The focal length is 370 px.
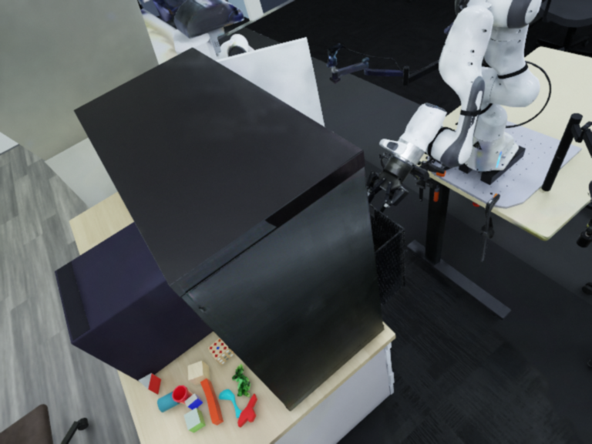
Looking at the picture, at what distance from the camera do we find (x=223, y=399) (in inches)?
46.76

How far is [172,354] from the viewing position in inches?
50.81

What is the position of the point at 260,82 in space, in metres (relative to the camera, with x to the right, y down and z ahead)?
(-0.113, -0.441, 1.154)

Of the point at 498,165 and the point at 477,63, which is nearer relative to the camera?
the point at 477,63

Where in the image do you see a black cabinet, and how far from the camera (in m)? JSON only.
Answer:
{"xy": [252, 254], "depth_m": 0.617}

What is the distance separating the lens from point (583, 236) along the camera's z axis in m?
0.94

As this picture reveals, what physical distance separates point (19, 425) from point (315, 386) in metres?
1.54

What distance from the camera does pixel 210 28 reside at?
197.6cm

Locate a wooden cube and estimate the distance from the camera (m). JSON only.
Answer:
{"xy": [200, 371], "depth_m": 1.206}

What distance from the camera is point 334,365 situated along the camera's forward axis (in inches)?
43.97

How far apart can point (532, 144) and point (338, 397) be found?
4.348 ft

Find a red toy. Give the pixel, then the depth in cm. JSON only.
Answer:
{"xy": [249, 415], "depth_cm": 111.9}

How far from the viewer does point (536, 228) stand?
133.7cm

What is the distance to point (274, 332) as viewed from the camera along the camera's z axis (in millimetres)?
799

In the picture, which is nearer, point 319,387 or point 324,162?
point 324,162

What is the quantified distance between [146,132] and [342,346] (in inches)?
30.78

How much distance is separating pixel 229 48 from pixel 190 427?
1.97 meters

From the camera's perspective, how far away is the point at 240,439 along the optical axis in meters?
1.10

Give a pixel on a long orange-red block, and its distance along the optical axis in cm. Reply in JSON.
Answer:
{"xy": [213, 417], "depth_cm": 112.4}

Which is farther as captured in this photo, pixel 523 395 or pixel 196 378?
pixel 523 395

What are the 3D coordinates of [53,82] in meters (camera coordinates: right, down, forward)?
(-0.964, -0.553, 1.454)
